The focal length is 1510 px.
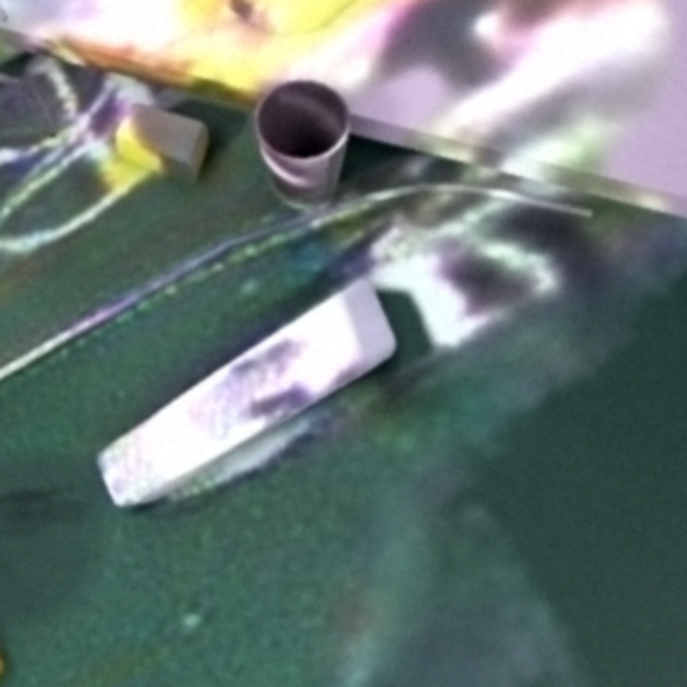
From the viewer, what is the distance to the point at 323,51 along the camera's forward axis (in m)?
0.98

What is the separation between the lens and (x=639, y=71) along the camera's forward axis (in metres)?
0.97

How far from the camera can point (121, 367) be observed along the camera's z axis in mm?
933

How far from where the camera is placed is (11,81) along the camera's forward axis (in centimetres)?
100.5

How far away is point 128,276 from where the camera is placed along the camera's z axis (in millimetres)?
957

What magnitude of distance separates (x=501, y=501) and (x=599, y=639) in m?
0.09

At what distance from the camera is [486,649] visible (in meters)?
0.87

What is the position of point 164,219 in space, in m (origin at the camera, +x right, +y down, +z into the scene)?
(-0.116, -0.081, 0.973)

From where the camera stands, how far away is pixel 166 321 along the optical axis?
3.101 feet

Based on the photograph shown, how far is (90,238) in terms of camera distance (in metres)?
0.97

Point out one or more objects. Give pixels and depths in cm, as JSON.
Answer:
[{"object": "purplish-grey cup", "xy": [306, 128], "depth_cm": 96.8}]

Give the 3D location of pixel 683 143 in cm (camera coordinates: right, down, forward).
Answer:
(21.5, -12.7, 95.2)
